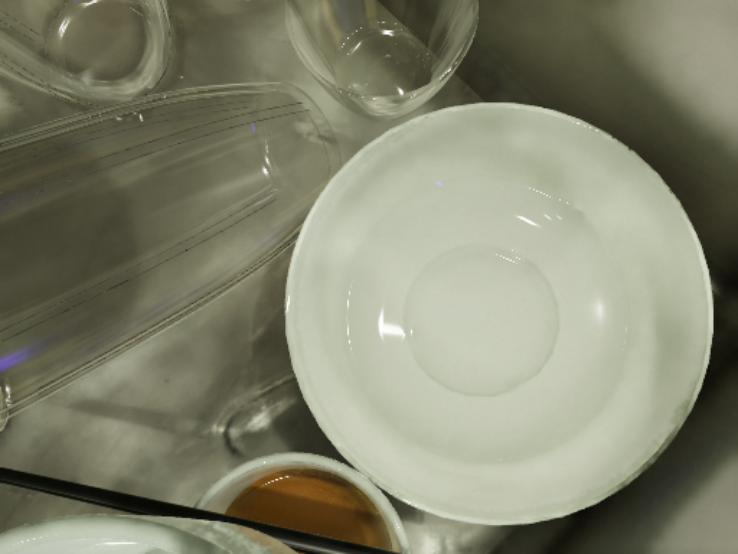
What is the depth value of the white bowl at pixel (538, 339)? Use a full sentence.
The estimated depth of the white bowl at pixel (538, 339) from the camera is 34.7 centimetres.
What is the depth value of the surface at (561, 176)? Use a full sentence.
The estimated depth of the surface at (561, 176) from the camera is 34.8 centimetres.
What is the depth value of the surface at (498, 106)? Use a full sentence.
The estimated depth of the surface at (498, 106) from the camera is 31.6 centimetres.
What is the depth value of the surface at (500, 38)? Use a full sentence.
The estimated depth of the surface at (500, 38) from the camera is 35.8 centimetres.
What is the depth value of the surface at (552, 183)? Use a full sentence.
The estimated depth of the surface at (552, 183) from the camera is 35.2 centimetres.
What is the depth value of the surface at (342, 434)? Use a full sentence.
The estimated depth of the surface at (342, 434) from the camera is 31.8 centimetres.
